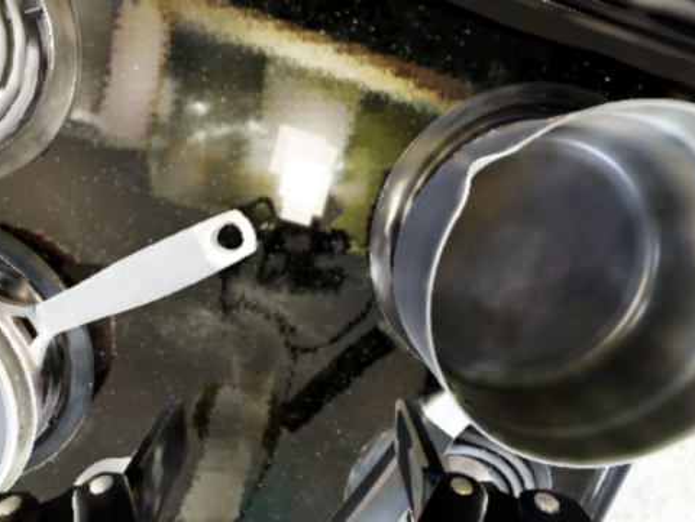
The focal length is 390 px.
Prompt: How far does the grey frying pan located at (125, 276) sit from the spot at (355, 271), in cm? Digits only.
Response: 16.7

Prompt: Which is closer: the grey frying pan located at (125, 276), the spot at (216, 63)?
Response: grey frying pan located at (125, 276)

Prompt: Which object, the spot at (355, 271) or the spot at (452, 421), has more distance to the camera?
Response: spot at (355, 271)

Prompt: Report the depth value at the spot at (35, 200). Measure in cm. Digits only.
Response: 27.1

